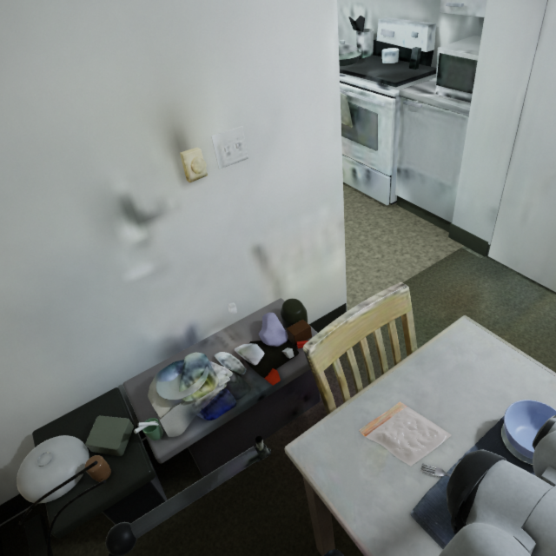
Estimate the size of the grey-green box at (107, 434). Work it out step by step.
Real size: about 14.1 cm
Edges: (92, 428), (128, 442)
Size in the image = sqrt((128 - 92)^2 + (442 - 428)^2) = 39 px
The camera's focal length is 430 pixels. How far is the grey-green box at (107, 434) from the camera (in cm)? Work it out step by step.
Distance from the camera = focal length * real size / size in the image = 430 * 14.1 / 39 = 155.5 cm
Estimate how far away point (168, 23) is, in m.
1.235
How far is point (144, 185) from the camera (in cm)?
142.8
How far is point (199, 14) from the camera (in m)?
1.269
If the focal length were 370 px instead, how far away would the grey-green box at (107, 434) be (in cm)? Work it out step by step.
Distance from the camera = focal length * real size / size in the image = 370 * 14.1 / 39 = 133.8 cm
